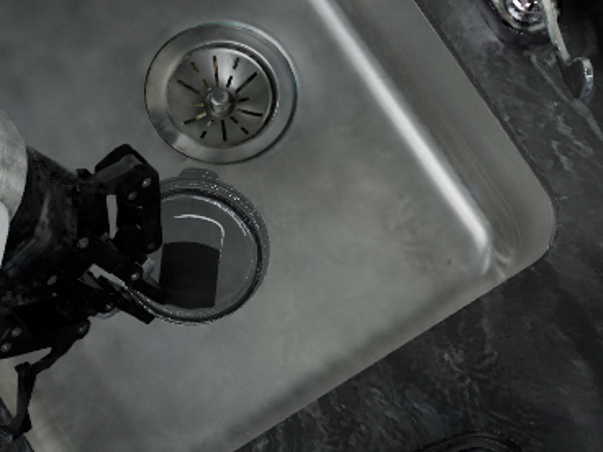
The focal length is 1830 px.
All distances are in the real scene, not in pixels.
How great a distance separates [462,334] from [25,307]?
14.35 inches

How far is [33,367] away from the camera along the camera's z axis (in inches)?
38.58

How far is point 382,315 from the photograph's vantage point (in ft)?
4.57

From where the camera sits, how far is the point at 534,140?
128.8 centimetres

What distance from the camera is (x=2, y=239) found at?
85.0cm

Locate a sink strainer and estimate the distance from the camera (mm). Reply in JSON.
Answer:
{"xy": [207, 102], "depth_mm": 1462}

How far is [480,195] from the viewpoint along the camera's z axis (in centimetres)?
140.8

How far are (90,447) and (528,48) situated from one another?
431 mm

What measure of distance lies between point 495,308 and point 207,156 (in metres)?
0.29

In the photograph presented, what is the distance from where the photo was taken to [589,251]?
1266 millimetres

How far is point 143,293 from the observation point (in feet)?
3.31

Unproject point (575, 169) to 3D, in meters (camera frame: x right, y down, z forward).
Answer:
(0.194, -0.040, 1.283)

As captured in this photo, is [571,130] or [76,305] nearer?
[76,305]

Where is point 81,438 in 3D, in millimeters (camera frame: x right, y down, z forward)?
(-161, 156, 1348)

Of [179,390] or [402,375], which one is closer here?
[402,375]

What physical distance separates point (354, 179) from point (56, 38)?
256mm

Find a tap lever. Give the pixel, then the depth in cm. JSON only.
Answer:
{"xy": [575, 71], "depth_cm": 120.5}

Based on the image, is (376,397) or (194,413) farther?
(194,413)

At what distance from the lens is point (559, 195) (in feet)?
4.19
